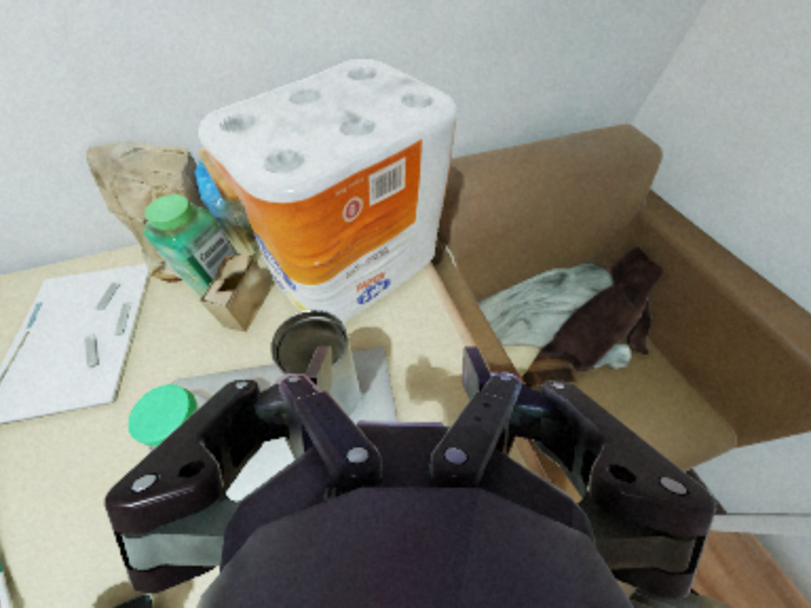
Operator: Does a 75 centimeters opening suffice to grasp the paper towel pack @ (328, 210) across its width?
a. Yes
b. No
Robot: a
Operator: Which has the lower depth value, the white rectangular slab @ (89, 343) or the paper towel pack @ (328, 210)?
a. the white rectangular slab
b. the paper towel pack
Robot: b
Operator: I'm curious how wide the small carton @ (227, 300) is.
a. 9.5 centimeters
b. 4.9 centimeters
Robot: a
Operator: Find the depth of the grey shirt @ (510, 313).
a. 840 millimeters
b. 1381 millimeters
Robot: a
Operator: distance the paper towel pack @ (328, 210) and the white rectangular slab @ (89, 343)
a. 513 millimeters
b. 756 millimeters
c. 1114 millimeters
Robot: a
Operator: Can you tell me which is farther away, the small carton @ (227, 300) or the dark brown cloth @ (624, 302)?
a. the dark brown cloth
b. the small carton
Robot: a
